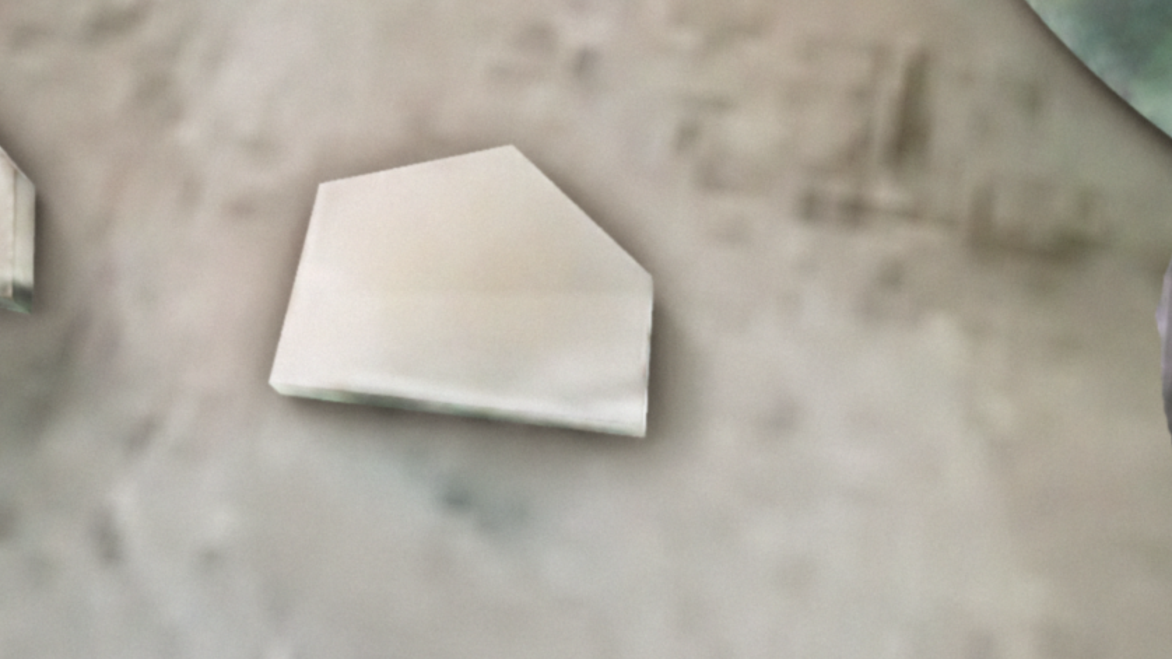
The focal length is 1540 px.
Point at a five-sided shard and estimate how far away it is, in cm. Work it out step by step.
Position in the image: (469, 291)
Endpoints: (300, 259), (653, 300)
Size in the image = sqrt((653 - 300)^2 + (300 - 259)^2) = 355 px
Physical size ≈ 5.6 cm
Depth = focal length * physical size / size in the image = 1540 * 5.6 / 355 = 24.3 cm
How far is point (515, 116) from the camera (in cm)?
26.3
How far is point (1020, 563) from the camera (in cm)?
23.0
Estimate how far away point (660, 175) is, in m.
0.258
